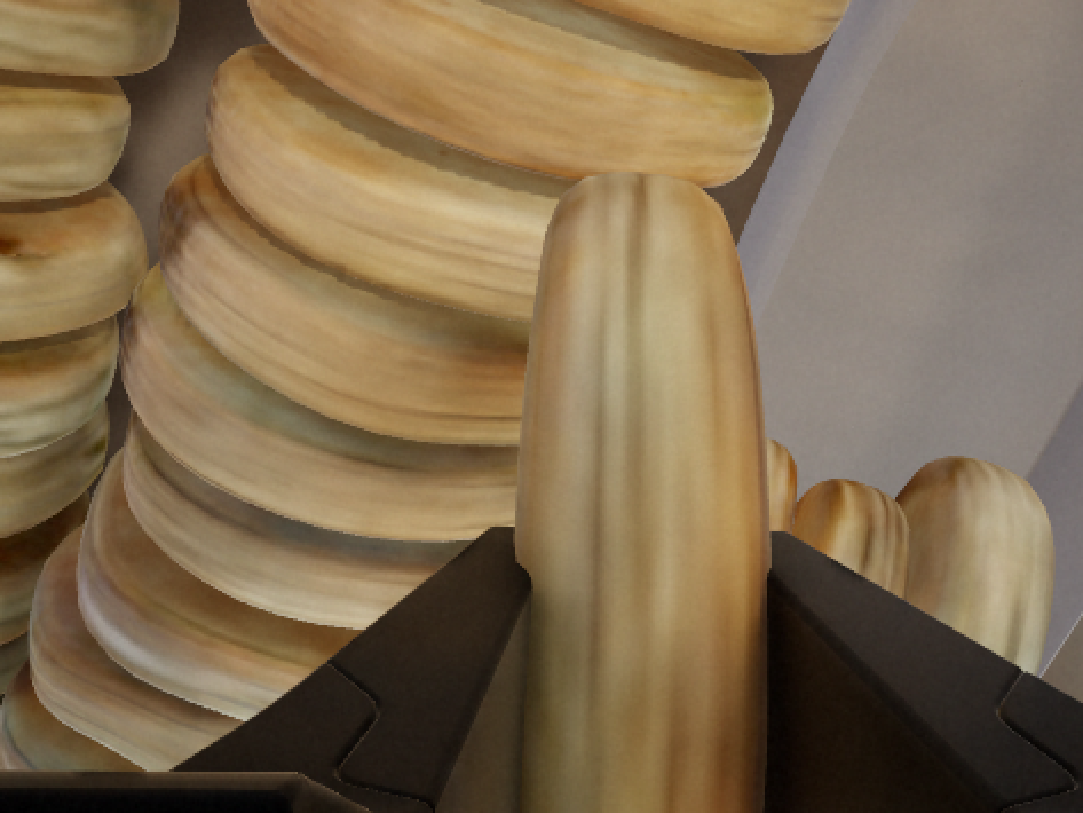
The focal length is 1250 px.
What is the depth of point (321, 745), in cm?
6.7
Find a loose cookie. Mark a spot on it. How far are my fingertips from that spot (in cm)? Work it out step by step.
Where the fingertips would meet: at (630, 584), depth ≈ 11.4 cm
Loose cookie: at (642, 262), depth ≈ 10.7 cm
Ahead = object depth − fingertip depth = 10.7 − 11.4 = -0.7 cm
Right of the fingertips ≈ 0.1 cm
Down from the fingertips ≈ -2.9 cm
Straight-line distance = √(ahead² + right² + down²) = √((-0.7)² + 0.1² + (-2.9)²) = 3.0 cm
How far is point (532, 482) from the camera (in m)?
0.10
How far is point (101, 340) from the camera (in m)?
0.28
